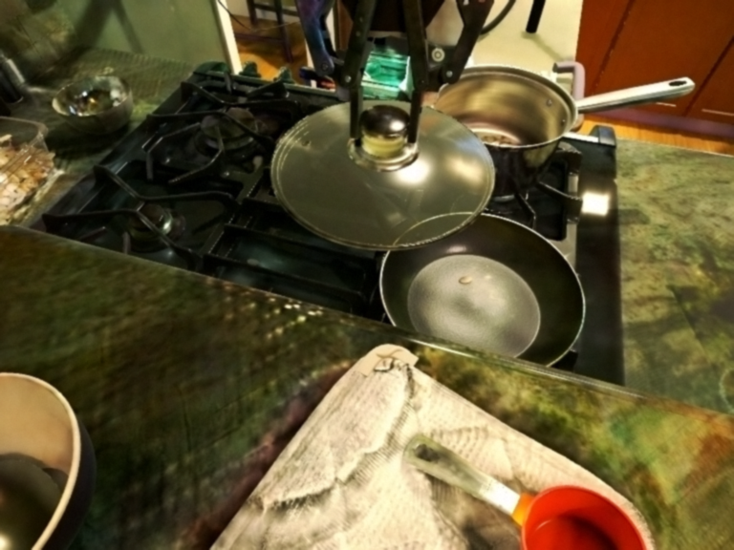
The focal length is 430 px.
Q: Q: distance between the grate at (x=217, y=172) and the orange cup at (x=590, y=520)? I need it in centimeters.
A: 59.3
Q: Q: distance between the shiny bowl at (x=75, y=100) and the glass pot lid at (x=386, y=195)? I need it in centimeters.
A: 70.8
Q: Q: distance between pixel (x=250, y=448) and pixel (x=216, y=104)? I need it in centimeters.
A: 70.6
Q: Q: distance between pixel (x=499, y=59) and pixel (x=613, y=518)? I need it in centimeters.
A: 121.8
Q: Q: distance between pixel (x=483, y=40) and pixel (x=612, y=475)? I need it in centimeters.
A: 127.1
Q: Can you tell me whether the grate at (x=217, y=172) or the shiny bowl at (x=75, y=100) is closer to the camera?
A: grate
